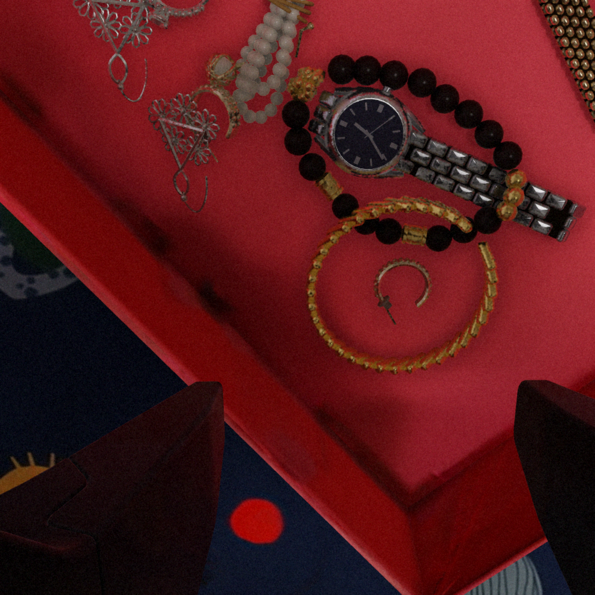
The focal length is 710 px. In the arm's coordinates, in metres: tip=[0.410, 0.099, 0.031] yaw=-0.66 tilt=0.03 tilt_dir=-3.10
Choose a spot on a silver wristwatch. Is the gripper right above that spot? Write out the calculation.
Silver wristwatch: pixel (366, 116)
Where the gripper would land: (344, 230)
Offset right in the image ≈ 0.005 m
Offset up in the image ≈ 0.036 m
Image right, in the arm's axes = (cos(yaw), sin(yaw)) = (cos(-0.66), sin(-0.66)) = (0.790, -0.613)
Image up, in the arm's axes = (-sin(yaw), cos(yaw)) = (0.613, 0.790)
Move = offset right · image right + offset up · image up = 0.005 · (0.790, -0.613) + 0.036 · (0.613, 0.790) = (0.026, 0.025) m
Target = tip + move = (0.410, 0.099) + (0.026, 0.025) = (0.436, 0.124) m
Length of the move = √(0.026² + 0.025²) = 0.036 m
Lined up (within 0.02 m)? 0.036 ≥ 0.02, so no
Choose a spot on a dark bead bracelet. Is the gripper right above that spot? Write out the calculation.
Dark bead bracelet: pixel (439, 96)
Where the gripper would land: (344, 230)
Offset right in the image ≈ 0.026 m
Offset up in the image ≈ 0.040 m
Image right, in the arm's axes = (cos(yaw), sin(yaw)) = (cos(-0.66), sin(-0.66)) = (0.790, -0.613)
Image up, in the arm's axes = (-sin(yaw), cos(yaw)) = (0.613, 0.790)
Move = offset right · image right + offset up · image up = 0.026 · (0.790, -0.613) + 0.040 · (0.613, 0.790) = (0.045, 0.016) m
Target = tip + move = (0.410, 0.099) + (0.045, 0.016) = (0.455, 0.115) m
Length of the move = √(0.045² + 0.016²) = 0.048 m
Lined up (within 0.02 m)? 0.048 ≥ 0.02, so no
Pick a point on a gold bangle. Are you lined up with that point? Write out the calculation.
Gold bangle: pixel (442, 211)
Where the gripper would land: (344, 230)
Offset right in the image ≈ 0.028 m
Offset up in the image ≈ 0.010 m
Image right, in the arm's axes = (cos(yaw), sin(yaw)) = (cos(-0.66), sin(-0.66)) = (0.790, -0.613)
Image up, in the arm's axes = (-sin(yaw), cos(yaw)) = (0.613, 0.790)
Move = offset right · image right + offset up · image up = 0.028 · (0.790, -0.613) + 0.010 · (0.613, 0.790) = (0.028, -0.009) m
Target = tip + move = (0.410, 0.099) + (0.028, -0.009) = (0.438, 0.090) m
Length of the move = √(0.028² + (-0.009)²) = 0.029 m
Lined up (within 0.02 m)? 0.029 ≥ 0.02, so no
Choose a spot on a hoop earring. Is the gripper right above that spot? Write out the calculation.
Hoop earring: pixel (417, 266)
Where the gripper would land: (344, 230)
Offset right in the image ≈ 0.023 m
Offset up in the image ≈ -0.010 m
Image right, in the arm's axes = (cos(yaw), sin(yaw)) = (cos(-0.66), sin(-0.66)) = (0.790, -0.613)
Image up, in the arm's axes = (-sin(yaw), cos(yaw)) = (0.613, 0.790)
Move = offset right · image right + offset up · image up = 0.023 · (0.790, -0.613) + (-0.010) · (0.613, 0.790) = (0.012, -0.022) m
Target = tip + move = (0.410, 0.099) + (0.012, -0.022) = (0.422, 0.077) m
Length of the move = √(0.012² + (-0.022)²) = 0.025 m
Lined up (within 0.02 m)? 0.025 ≥ 0.02, so no
